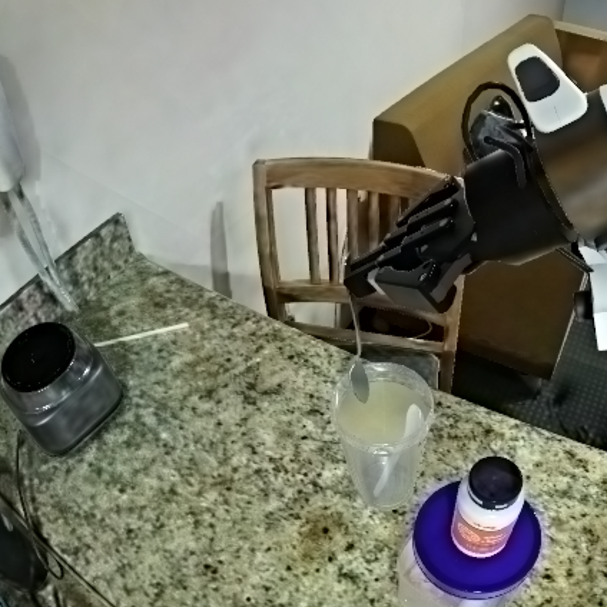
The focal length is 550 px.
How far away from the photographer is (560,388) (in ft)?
6.028

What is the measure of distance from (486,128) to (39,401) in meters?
1.722

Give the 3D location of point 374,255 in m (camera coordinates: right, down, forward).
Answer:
(0.053, -0.036, 0.411)

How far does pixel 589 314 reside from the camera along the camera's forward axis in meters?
0.321

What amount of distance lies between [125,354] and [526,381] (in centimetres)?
151.1

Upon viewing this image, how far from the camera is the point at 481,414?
71.7cm

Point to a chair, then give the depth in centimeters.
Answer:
(338, 173), 111.0 centimeters

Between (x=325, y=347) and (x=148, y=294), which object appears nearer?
(x=325, y=347)

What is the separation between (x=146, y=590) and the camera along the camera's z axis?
596mm

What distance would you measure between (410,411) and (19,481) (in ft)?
1.882

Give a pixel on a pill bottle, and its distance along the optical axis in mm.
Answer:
(481, 526), 370 mm

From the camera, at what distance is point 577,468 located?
630 mm

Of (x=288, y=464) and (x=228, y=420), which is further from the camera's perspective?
(x=228, y=420)

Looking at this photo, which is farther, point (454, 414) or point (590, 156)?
point (454, 414)

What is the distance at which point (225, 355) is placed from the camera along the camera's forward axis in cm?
85.1

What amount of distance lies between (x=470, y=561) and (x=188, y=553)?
0.363m

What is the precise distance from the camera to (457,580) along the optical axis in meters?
0.407

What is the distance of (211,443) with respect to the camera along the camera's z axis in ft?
2.429

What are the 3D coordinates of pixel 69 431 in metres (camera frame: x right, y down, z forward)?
(-0.338, 0.180, 0.726)
